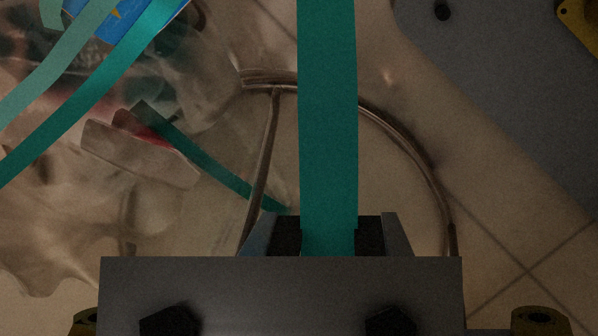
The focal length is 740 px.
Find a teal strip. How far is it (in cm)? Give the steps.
Pixel: (327, 83)
Edge pixels: (297, 102), (358, 101)
Size in the image = √((358 − 297)² + (102 − 101)²) = 61 px
Physical size ≈ 1.5 cm
Distance from the camera = focal length × physical size / size in the image = 740 × 1.5 / 61 = 18.2 cm
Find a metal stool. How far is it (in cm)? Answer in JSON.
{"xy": [245, 227], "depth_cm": 56.1}
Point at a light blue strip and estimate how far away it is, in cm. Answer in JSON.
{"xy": [94, 12], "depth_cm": 50.6}
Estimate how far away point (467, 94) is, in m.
0.814
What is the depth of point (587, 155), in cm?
84.3
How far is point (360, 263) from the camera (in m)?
0.055
